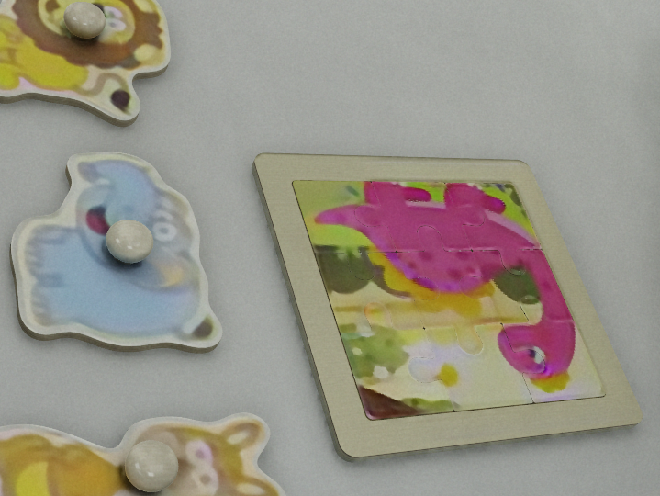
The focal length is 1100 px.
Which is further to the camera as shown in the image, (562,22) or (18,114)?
(562,22)

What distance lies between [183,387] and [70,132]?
9.3 cm

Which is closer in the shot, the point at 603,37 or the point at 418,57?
the point at 418,57

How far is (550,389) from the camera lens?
13.68 inches

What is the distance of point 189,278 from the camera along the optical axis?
0.324 m

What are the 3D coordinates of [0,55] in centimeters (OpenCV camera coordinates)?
(-10.3, -6.0, 34.9)

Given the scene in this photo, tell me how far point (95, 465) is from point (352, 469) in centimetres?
7.3

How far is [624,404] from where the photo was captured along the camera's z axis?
0.356 meters

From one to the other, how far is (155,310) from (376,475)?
3.08 inches

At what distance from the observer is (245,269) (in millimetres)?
338

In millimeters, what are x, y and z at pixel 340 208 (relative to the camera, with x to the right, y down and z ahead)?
(3, -13, 361)

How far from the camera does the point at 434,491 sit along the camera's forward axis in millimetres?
315

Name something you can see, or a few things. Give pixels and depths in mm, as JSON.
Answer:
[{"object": "wooden dinosaur puzzle board", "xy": [401, 434], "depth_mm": 318}]

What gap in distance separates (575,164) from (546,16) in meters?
0.088

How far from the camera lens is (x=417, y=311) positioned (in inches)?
13.66

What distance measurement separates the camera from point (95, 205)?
0.328m

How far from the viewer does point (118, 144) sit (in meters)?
0.350

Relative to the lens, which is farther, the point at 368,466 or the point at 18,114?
the point at 18,114
